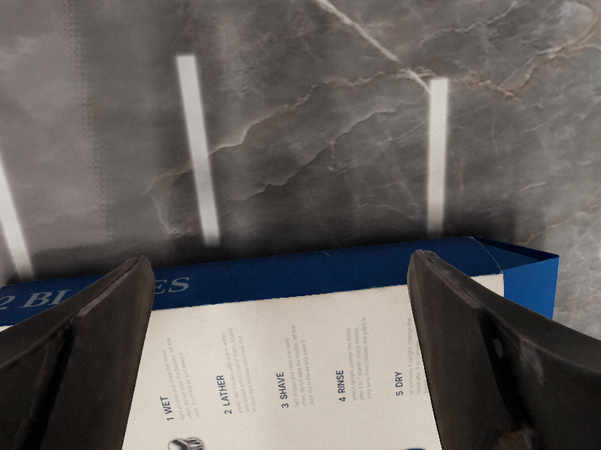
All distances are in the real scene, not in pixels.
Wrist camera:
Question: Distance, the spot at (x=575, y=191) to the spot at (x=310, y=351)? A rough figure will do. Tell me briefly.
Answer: Just about 12 cm.

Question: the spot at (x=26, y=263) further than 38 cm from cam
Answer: no

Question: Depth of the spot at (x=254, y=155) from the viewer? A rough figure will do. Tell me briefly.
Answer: 19 cm, roughly.

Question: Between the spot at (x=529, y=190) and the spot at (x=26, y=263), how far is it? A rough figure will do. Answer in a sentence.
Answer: I'd say 20 cm.

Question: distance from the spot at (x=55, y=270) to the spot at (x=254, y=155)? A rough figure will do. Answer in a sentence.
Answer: I get 9 cm.

